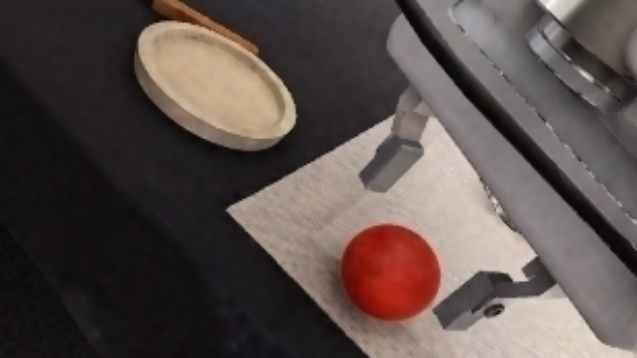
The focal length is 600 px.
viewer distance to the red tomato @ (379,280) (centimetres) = 33
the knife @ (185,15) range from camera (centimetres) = 47
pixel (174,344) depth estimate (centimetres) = 32
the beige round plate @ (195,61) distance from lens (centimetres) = 44
